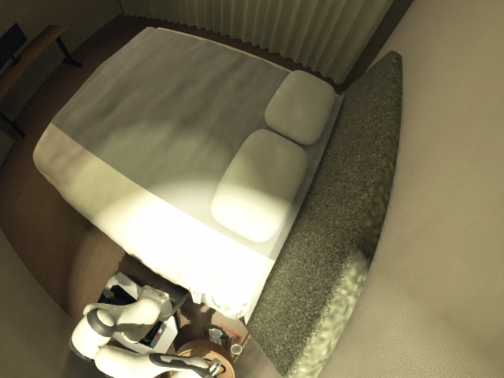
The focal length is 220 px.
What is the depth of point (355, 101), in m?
1.340
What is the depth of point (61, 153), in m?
1.230
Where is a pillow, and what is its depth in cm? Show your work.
Location: (241, 198)
Opposite edges: (227, 169), (292, 201)
Span in the image = sqrt((292 - 227)^2 + (201 - 169)^2) = 72 px
Real span ≈ 40.4 cm
Depth = focal length * real span / span in the image = 220 * 40.4 / 72 = 123.4 cm
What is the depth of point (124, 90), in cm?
142.9
